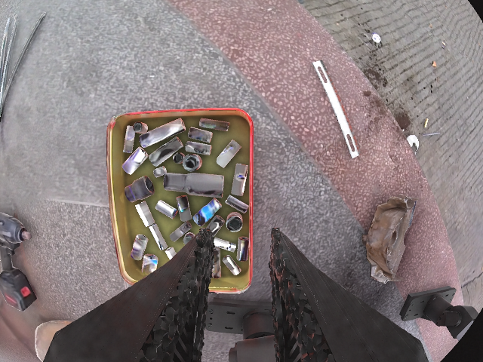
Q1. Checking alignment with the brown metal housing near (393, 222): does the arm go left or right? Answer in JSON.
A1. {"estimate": "right"}

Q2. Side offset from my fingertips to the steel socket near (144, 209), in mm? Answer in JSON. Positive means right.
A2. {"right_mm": -164}

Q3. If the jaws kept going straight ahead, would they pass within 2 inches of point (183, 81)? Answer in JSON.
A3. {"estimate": false}

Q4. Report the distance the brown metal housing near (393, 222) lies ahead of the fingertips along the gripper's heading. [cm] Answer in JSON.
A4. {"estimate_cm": 17.9}

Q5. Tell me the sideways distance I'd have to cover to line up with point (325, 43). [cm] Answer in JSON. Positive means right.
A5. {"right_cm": 14.4}

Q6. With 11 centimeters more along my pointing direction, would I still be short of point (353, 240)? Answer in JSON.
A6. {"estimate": true}

